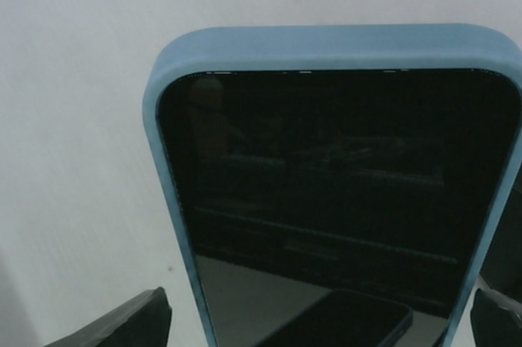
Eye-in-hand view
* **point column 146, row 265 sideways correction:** left 8.6 cm
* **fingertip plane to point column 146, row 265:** 8.6 cm
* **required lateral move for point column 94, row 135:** left
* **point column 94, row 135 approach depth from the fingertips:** 14.7 cm
